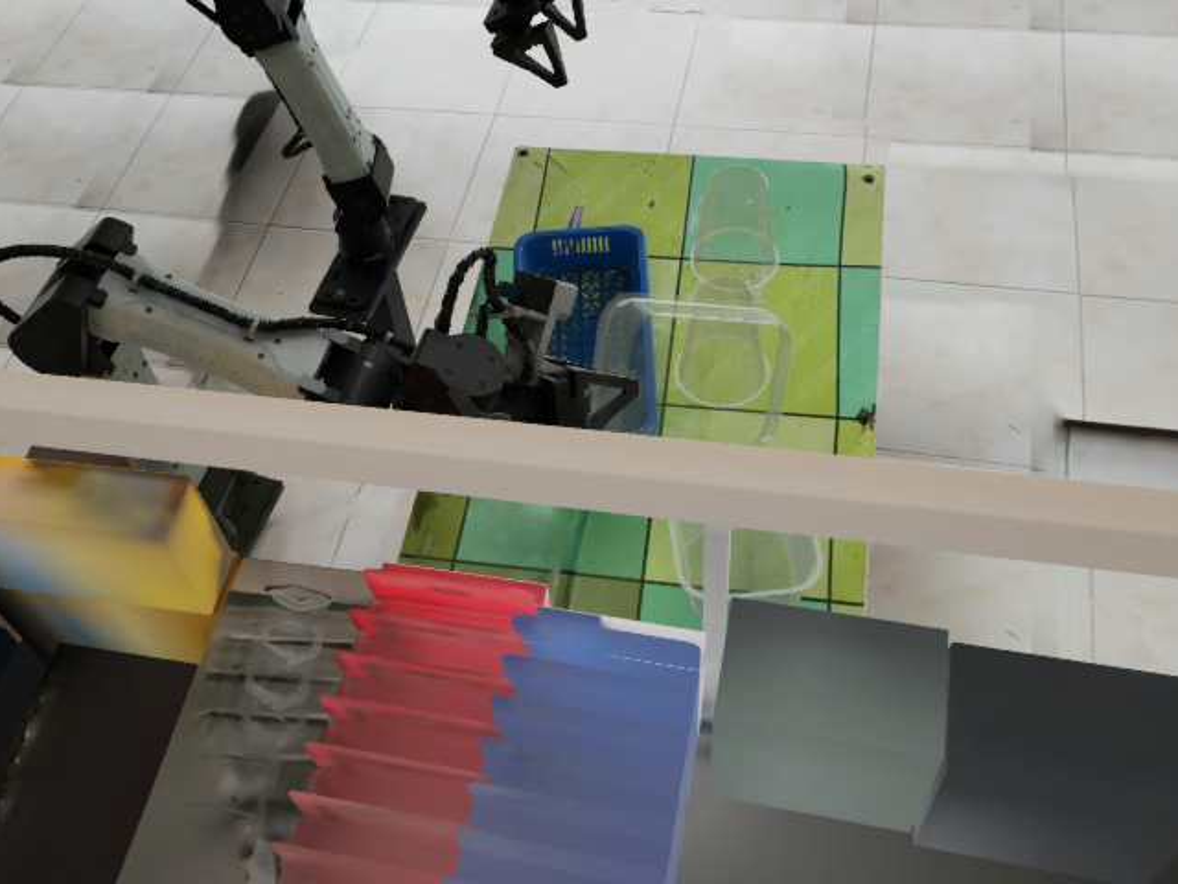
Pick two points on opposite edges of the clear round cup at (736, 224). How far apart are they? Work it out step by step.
Actual size ≈ 8.6 cm
Endpoints: (699, 219), (772, 230)
Apparent size = √((772 - 699)² + (230 - 219)²) = 74 px
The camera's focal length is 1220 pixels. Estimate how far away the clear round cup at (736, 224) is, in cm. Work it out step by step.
Depth = focal length · actual size / apparent size = 1220 · 8.6 / 74 = 141.8 cm
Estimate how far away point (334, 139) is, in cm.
139.3
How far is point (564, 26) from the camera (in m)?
1.30
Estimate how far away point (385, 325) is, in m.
1.65
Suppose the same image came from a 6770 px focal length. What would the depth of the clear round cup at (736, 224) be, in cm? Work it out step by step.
Depth = focal length · actual size / apparent size = 6770 · 8.6 / 74 = 786.8 cm
